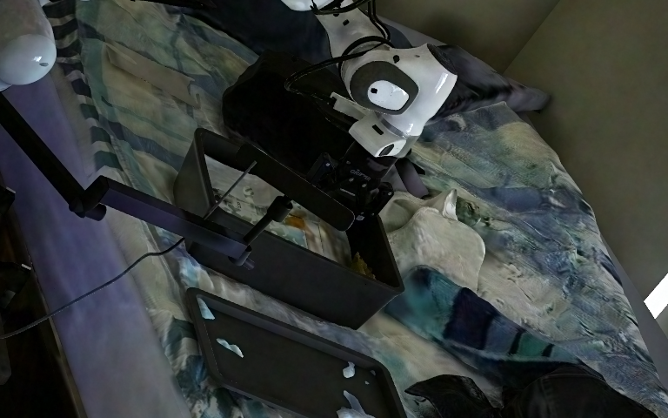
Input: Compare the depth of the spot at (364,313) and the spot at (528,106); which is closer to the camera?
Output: The spot at (364,313)
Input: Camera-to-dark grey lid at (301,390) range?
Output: About 3.29 metres
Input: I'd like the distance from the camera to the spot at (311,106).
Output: About 3.79 metres
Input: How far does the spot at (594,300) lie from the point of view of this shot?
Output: About 4.04 metres
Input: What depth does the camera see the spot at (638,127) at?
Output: About 4.67 metres
